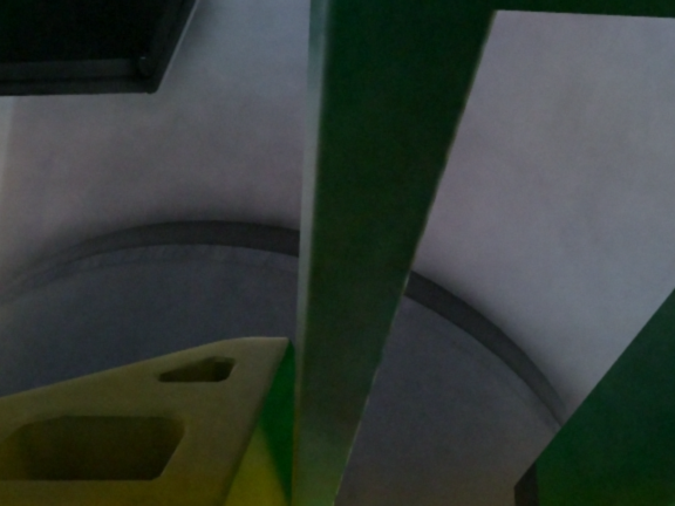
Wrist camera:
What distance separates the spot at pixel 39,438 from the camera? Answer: 6.1cm
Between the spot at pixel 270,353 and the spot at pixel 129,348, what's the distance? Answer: 16.0cm
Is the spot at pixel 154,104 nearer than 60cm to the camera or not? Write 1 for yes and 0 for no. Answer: 1
